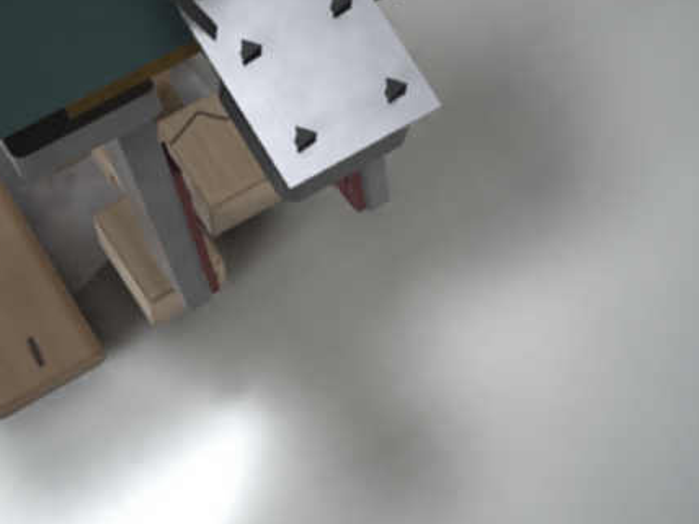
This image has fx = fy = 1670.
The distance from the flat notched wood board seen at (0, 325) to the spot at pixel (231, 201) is six centimetres.
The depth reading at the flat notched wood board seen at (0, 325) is thirty-eight centimetres.
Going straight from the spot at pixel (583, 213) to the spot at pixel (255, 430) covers ten centimetres.
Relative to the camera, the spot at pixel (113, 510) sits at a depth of thirty-eight centimetres.
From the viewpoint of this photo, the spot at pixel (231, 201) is thirty-eight centimetres away.
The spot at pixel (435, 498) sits thirty-eight centimetres from the camera.
